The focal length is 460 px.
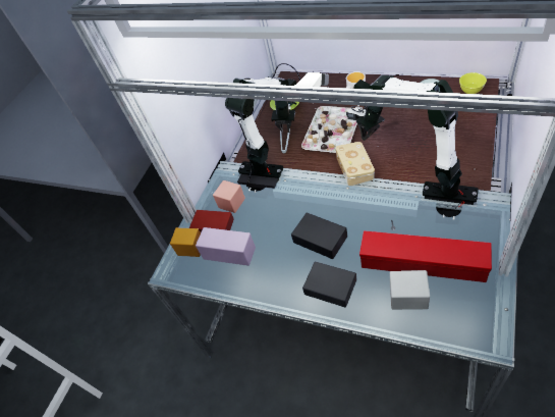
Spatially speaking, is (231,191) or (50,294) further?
(50,294)

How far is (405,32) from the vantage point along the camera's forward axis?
3.699ft

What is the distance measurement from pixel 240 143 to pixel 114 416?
59.10 inches

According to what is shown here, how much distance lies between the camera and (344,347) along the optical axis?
7.524ft

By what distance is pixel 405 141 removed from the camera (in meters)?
2.046

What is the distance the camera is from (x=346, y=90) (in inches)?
46.93

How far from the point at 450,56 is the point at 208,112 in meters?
1.191

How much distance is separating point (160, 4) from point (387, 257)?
1.040 meters

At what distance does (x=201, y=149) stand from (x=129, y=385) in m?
1.304

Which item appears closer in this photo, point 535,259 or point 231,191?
point 231,191

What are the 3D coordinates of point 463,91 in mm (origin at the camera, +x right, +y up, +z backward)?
(865, 544, -2158)

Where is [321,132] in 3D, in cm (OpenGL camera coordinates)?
(20.4, 35.6, -216.1)

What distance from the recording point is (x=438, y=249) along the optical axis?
5.124ft

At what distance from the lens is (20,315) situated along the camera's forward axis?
2794 mm

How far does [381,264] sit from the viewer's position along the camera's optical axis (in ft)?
5.340

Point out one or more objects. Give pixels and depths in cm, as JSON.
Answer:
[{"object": "white floral tray", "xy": [333, 110], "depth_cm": 225.9}, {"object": "white box", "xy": [405, 290], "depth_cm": 149.6}, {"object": "red box", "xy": [378, 254], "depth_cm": 159.3}]

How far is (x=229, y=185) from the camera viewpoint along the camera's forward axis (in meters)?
1.947

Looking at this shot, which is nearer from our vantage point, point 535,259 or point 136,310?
point 535,259
